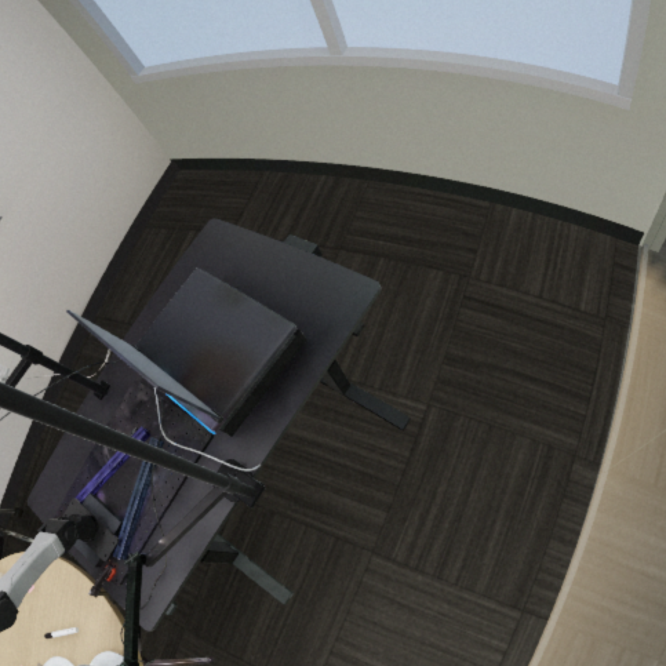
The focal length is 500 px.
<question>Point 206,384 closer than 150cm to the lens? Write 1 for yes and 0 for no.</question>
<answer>1</answer>
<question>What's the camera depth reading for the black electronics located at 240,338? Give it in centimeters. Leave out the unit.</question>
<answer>109.4</answer>
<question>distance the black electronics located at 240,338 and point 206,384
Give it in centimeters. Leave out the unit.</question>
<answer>12.6</answer>
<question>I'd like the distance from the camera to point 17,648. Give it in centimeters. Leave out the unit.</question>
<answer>111.4</answer>
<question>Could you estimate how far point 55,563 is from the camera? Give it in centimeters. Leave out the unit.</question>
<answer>121.7</answer>
